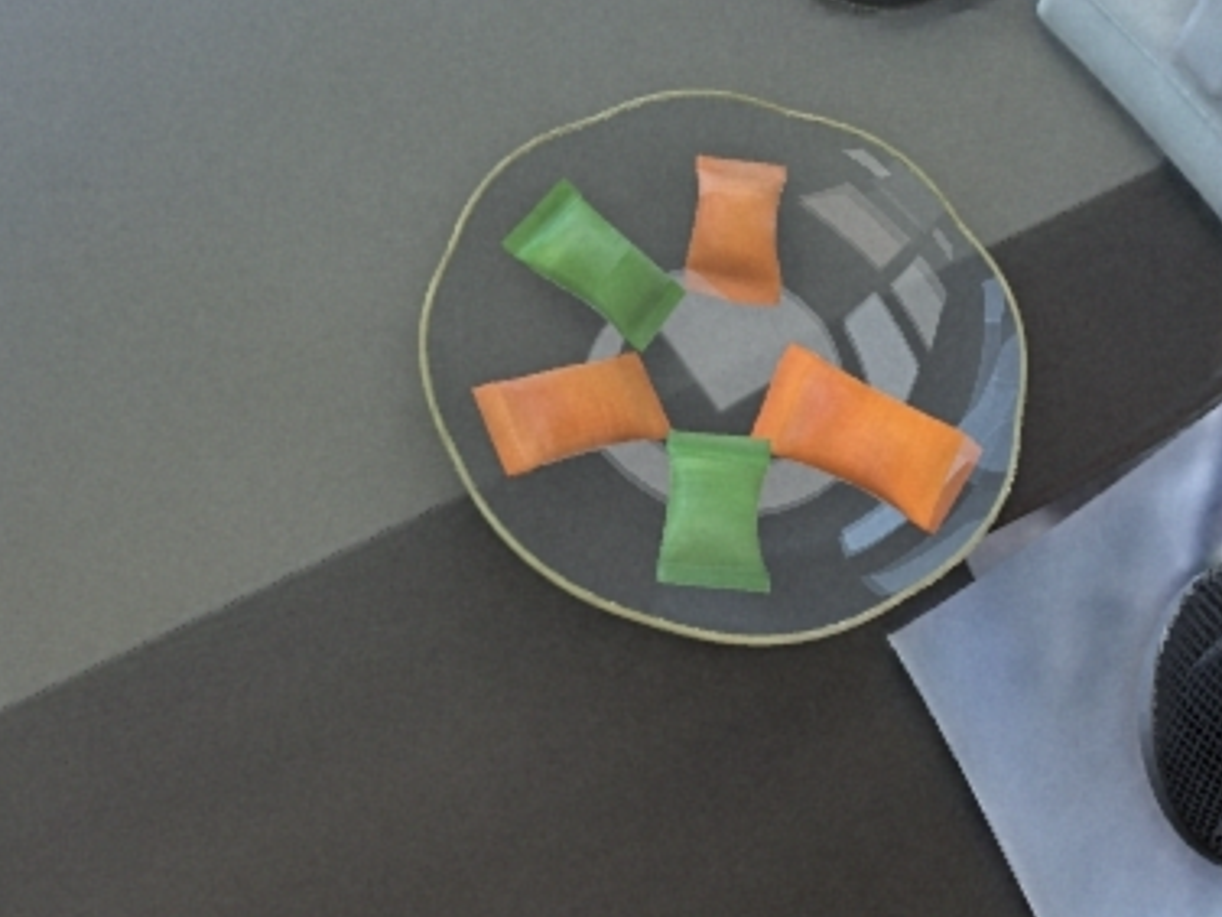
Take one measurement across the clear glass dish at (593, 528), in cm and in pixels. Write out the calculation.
Actual span ≈ 15.5 cm
Edge pixels: (429, 284), (1016, 452)
Apparent span = √((1016 - 429)² + (452 - 284)²) = 611 px
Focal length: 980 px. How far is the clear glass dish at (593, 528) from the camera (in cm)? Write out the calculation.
Distance = focal length × actual span / apparent span = 980 × 15.5 / 611 = 24.9 cm
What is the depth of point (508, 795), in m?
0.222
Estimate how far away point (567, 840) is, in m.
0.218
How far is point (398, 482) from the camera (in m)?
0.252
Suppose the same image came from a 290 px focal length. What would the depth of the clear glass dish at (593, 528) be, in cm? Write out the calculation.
Distance = focal length × actual span / apparent span = 290 × 15.5 / 611 = 7.4 cm
